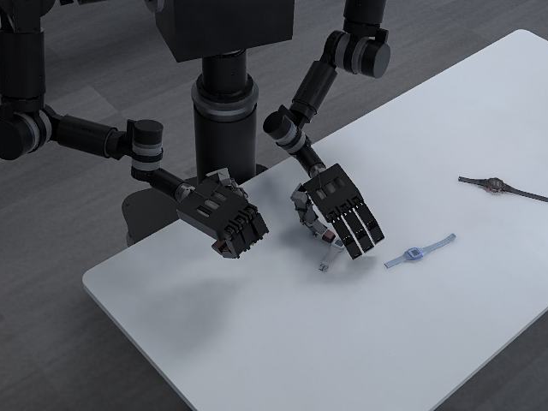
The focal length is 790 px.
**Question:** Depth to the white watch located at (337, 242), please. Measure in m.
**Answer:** The white watch located at (337, 242) sits about 2.02 m away.

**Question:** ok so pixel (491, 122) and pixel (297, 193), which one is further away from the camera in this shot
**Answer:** It's pixel (491, 122).

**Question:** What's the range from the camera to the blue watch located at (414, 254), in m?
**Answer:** Maybe 1.99 m.

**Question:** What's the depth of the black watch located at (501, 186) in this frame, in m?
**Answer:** The black watch located at (501, 186) sits about 2.18 m away.

